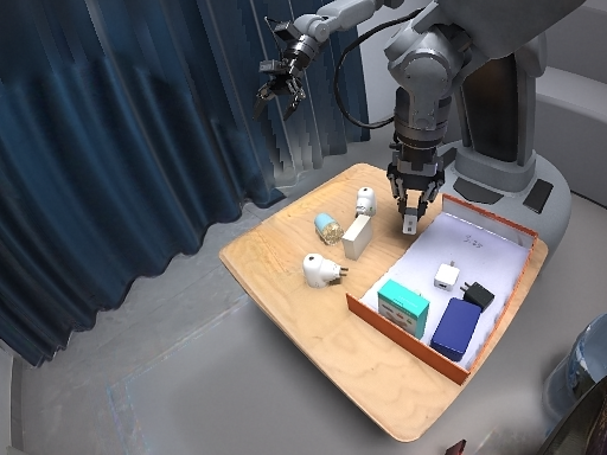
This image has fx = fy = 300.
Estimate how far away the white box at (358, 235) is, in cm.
56.0
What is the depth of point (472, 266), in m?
0.471
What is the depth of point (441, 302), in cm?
43.6
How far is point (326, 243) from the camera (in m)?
0.607
